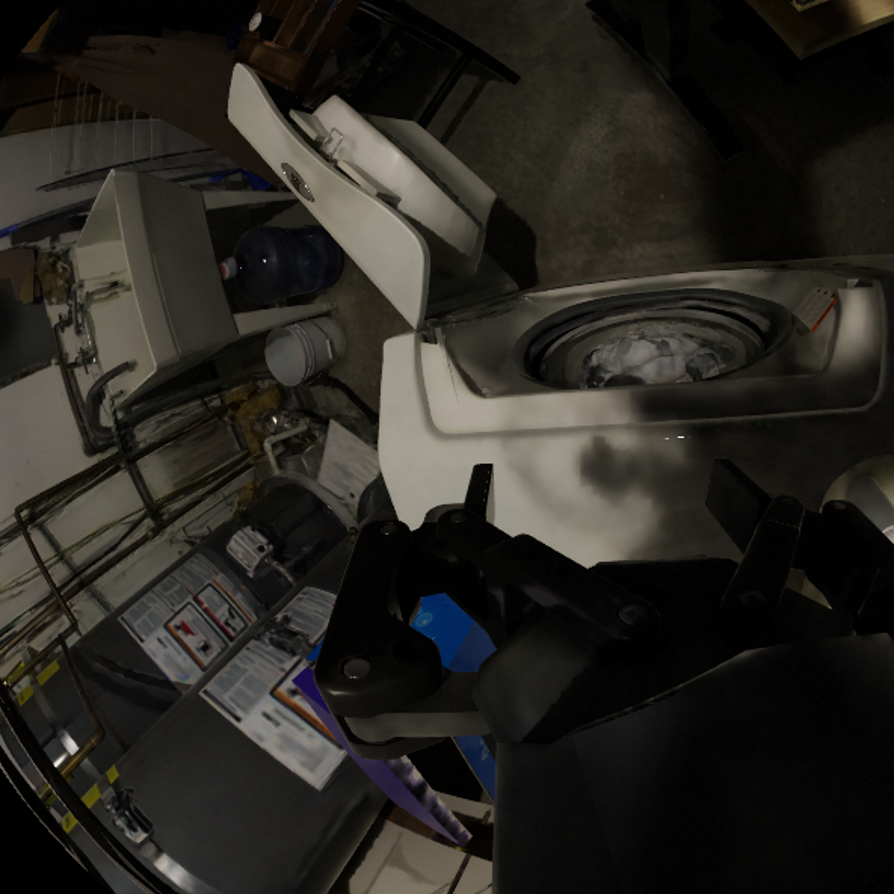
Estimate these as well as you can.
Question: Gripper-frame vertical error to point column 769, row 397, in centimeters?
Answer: Down by 2.1 cm

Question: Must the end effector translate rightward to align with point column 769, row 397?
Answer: Yes

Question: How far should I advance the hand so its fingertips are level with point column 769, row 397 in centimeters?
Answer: About 20.9 cm

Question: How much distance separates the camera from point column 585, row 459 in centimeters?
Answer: About 43.3 cm

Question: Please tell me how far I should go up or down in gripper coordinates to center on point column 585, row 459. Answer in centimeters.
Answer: Down by 10.0 cm

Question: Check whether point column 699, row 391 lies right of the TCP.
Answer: Yes

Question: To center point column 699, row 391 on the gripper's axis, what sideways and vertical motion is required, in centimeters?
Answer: Right by 15.2 cm / down by 2.5 cm

